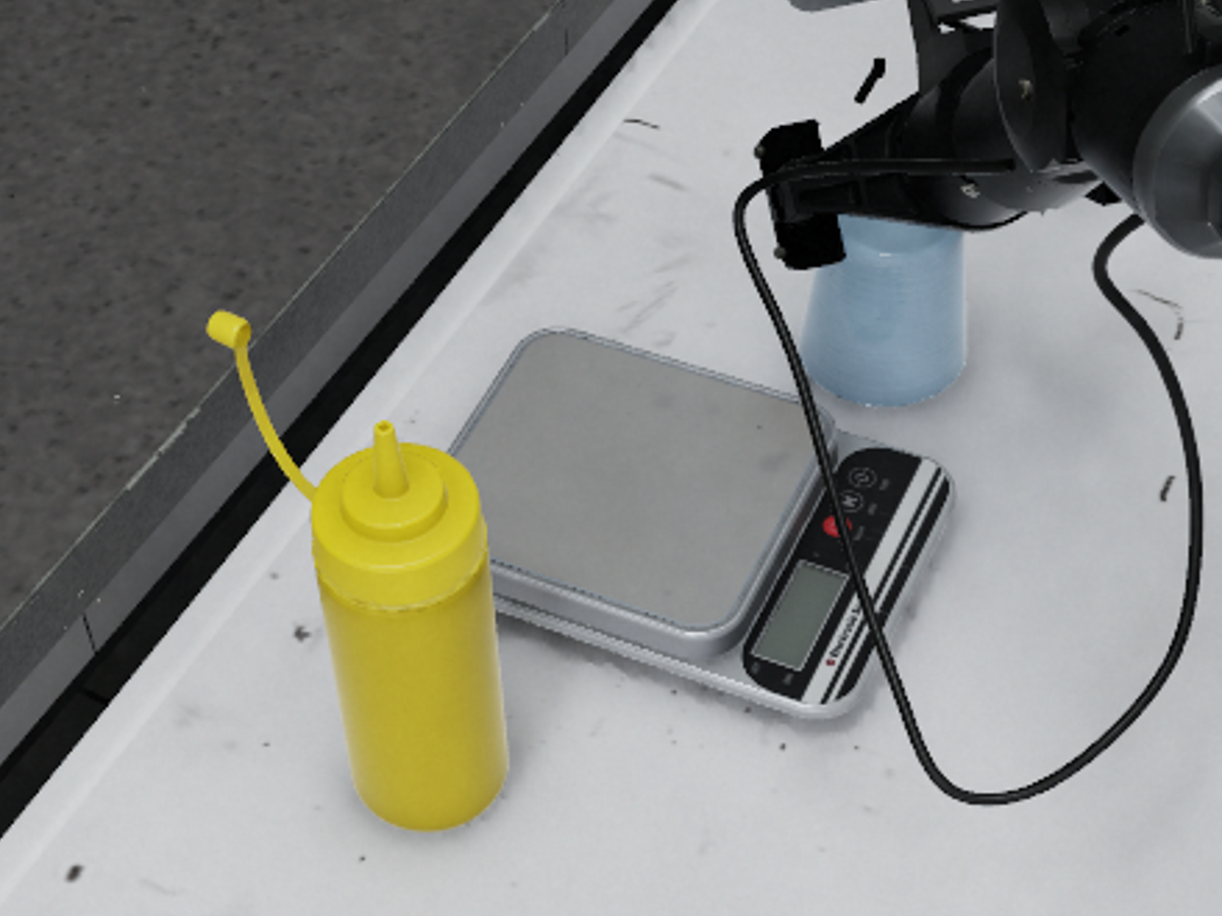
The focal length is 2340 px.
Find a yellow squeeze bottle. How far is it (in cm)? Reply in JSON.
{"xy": [421, 780], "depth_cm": 88.8}
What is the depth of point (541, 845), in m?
0.912
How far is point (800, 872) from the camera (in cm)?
89.3
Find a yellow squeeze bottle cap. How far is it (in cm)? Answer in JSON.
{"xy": [432, 530], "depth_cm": 79.9}
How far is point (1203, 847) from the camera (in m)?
0.883
